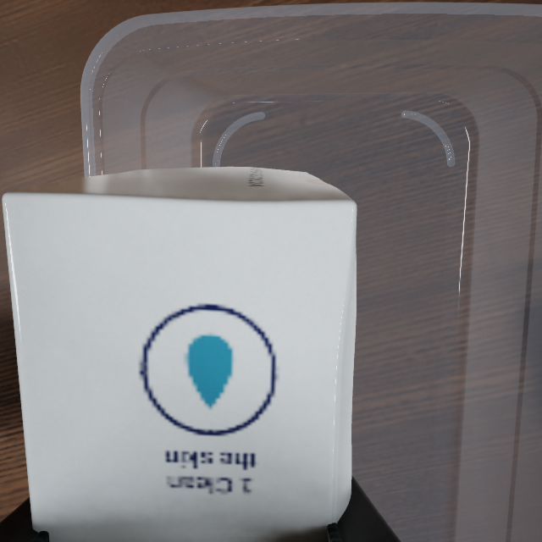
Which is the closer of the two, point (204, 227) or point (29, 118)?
Point (204, 227).
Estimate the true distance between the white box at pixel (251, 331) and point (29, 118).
8.8 inches.
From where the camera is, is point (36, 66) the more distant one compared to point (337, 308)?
Yes.
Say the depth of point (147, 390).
2.7 inches.
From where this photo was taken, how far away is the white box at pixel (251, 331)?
2.7 inches.
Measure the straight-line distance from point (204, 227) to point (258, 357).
0.6 inches.
